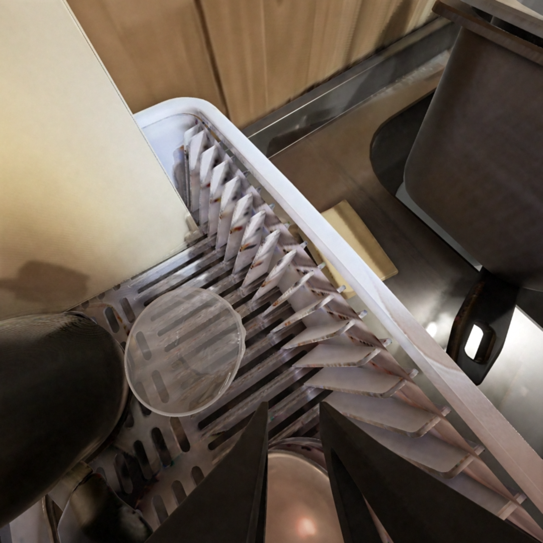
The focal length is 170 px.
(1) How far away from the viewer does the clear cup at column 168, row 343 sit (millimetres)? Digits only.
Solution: 153
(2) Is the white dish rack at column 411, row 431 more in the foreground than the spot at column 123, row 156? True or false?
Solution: true
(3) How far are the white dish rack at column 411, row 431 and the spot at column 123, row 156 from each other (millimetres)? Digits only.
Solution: 236
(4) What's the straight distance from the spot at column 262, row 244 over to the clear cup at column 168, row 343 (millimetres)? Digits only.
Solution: 126
